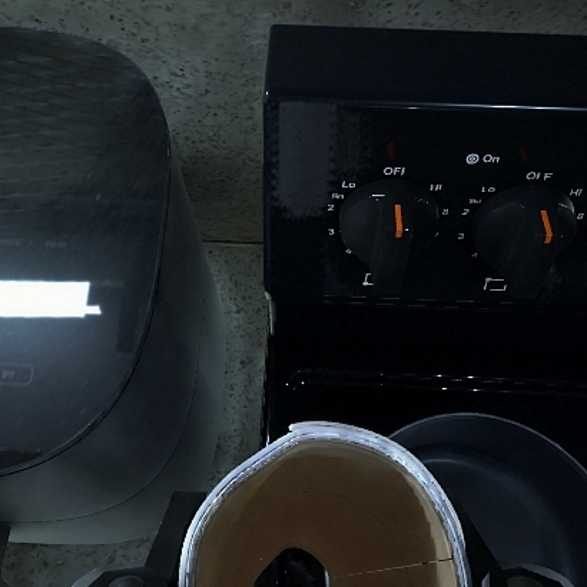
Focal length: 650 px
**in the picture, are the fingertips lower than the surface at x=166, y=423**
Yes.

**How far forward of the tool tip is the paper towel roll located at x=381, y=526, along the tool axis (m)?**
Roughly 0.007 m ahead of the tips.

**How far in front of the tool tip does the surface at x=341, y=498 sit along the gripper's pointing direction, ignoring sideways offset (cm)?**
1.9 cm more.

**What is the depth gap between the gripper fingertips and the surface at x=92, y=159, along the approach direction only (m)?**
0.211 m along the approach axis.

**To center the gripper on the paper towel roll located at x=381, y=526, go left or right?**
right

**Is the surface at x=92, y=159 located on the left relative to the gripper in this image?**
yes

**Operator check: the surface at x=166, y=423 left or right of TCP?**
Should be left.

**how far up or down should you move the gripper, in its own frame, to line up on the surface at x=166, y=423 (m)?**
Shift 0.047 m down.

